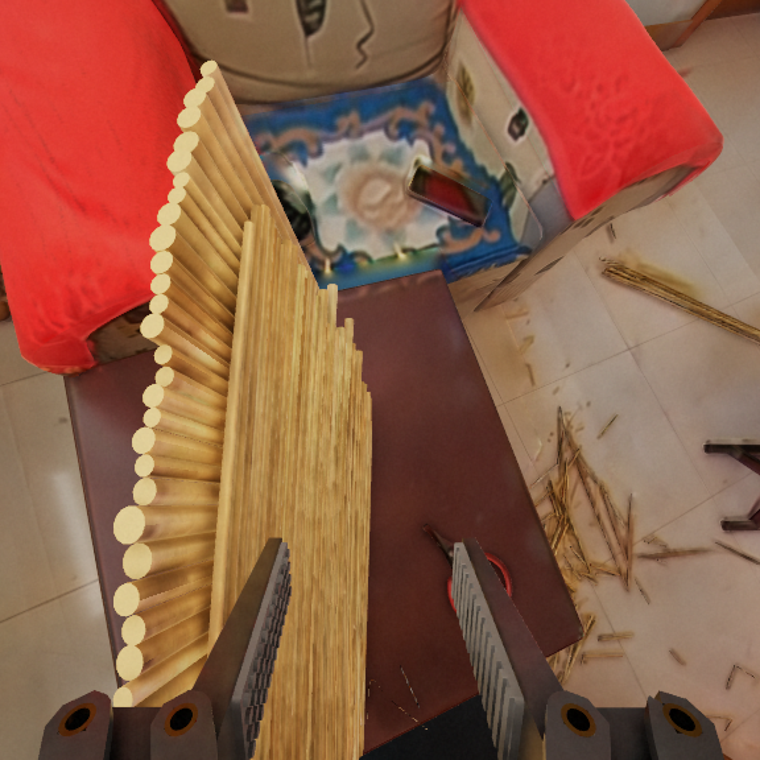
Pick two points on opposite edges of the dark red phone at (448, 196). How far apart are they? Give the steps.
Physical span: about 16.4 cm
Edges: (411, 178), (487, 216)
Apparent span = sqrt((487 - 411)^2 + (216 - 178)^2) = 85 px
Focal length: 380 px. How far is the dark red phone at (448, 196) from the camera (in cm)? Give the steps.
Distance = focal length * physical span / apparent span = 380 * 16.4 / 85 = 73.3 cm
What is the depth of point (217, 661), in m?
0.091
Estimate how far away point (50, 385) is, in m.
0.919
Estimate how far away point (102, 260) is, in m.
0.424
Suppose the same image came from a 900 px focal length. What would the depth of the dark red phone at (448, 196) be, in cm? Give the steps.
Distance = focal length * physical span / apparent span = 900 * 16.4 / 85 = 173.6 cm
